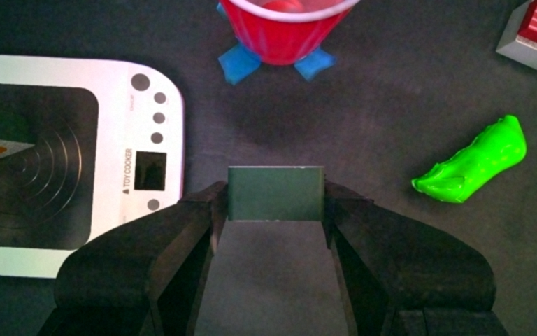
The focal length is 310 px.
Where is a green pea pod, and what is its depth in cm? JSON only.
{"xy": [492, 147], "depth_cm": 22.1}
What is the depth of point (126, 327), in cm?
6.1
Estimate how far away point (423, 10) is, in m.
0.255
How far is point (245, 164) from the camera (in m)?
0.253
